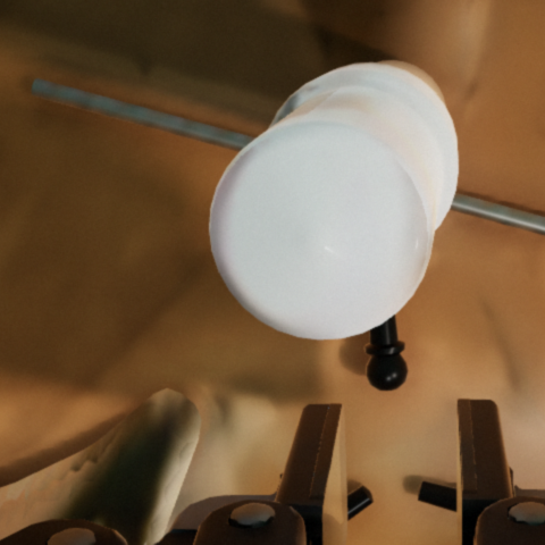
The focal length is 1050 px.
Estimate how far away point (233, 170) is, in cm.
8.2
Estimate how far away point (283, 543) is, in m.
0.111
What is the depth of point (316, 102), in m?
0.099
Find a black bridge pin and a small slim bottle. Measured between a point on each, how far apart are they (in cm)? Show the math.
Black bridge pin: at (378, 371), depth ~ 18.5 cm
Small slim bottle: at (313, 246), depth ~ 8.1 cm
Offset in the image plane ~ 1.9 cm
Depth offset = 18.5 - 8.1 = 10.4 cm
Distance = sqrt(offset in the image plane**2 + depth offset**2) = sqrt(1.9**2 + 10.4**2) = 10.6 cm
